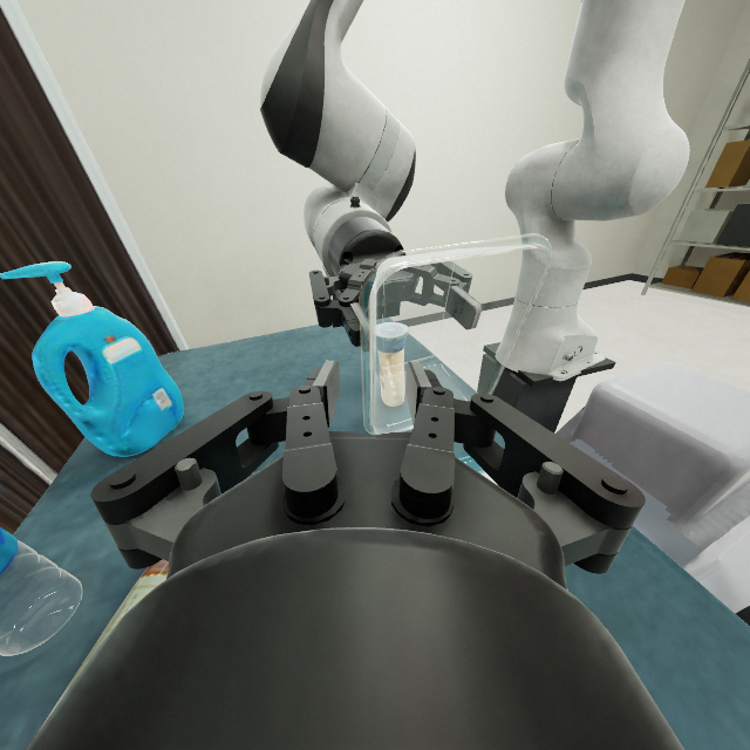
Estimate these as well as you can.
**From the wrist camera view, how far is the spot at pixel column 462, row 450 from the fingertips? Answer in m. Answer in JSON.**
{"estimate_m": 0.323}

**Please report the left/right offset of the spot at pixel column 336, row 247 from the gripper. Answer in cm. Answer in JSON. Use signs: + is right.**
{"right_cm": -3.8}

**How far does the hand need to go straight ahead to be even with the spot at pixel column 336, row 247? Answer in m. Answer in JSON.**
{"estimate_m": 0.161}

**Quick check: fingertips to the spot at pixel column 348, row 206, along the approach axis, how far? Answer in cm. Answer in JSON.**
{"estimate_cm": 19.9}

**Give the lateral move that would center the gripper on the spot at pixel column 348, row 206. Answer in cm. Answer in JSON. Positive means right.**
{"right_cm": -2.8}

